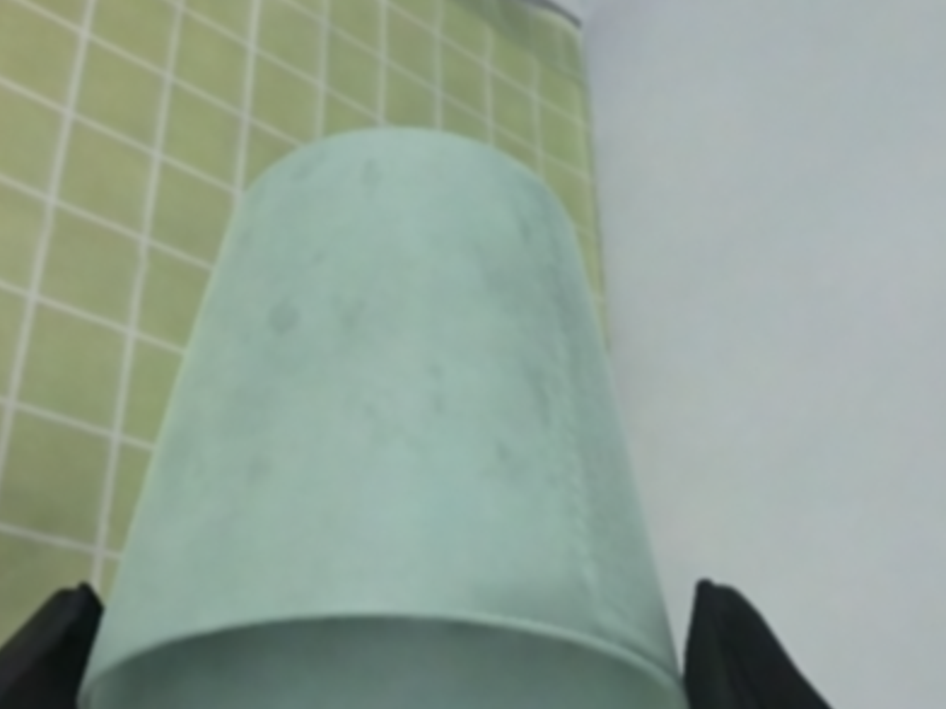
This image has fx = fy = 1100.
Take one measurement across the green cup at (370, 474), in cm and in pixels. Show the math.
True size ≈ 6.3 cm
Endpoints: (166, 412), (656, 561)
Size in pixels = √((656 - 166)² + (561 - 412)²) = 512 px
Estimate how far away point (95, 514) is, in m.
0.397
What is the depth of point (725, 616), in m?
0.134
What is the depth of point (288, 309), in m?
0.136
